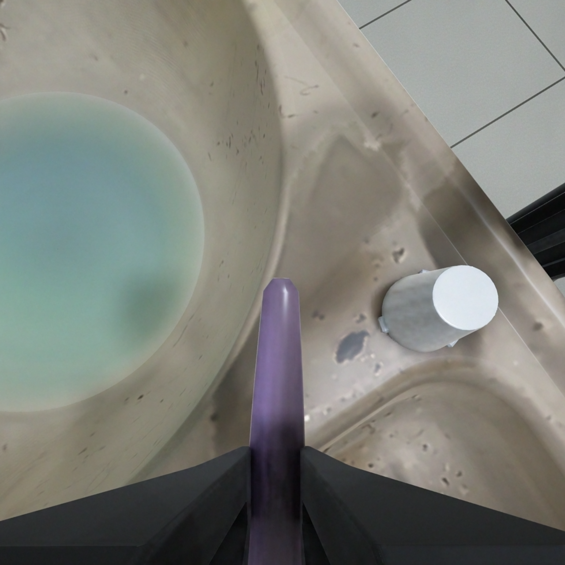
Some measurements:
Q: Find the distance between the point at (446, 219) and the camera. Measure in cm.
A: 20.8
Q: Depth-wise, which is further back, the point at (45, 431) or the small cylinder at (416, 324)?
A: point at (45, 431)
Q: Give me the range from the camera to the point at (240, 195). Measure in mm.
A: 326
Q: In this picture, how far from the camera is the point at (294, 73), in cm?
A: 22.5
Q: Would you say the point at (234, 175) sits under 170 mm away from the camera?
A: no
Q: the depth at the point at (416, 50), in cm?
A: 125.6
